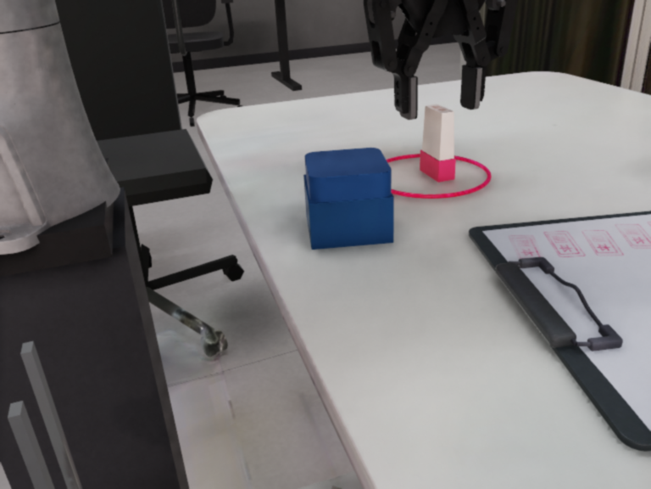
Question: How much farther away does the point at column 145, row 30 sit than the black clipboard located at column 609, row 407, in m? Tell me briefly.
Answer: Something like 1.38 metres.

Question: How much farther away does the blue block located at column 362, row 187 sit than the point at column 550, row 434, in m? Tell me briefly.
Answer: Something like 0.15 metres.

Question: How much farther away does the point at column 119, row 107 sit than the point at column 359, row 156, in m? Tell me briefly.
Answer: Something like 1.26 metres.

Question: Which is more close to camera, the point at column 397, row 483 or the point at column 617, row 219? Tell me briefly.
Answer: The point at column 397, row 483, by the look of it.

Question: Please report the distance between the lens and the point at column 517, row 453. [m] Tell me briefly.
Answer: About 0.26 metres.

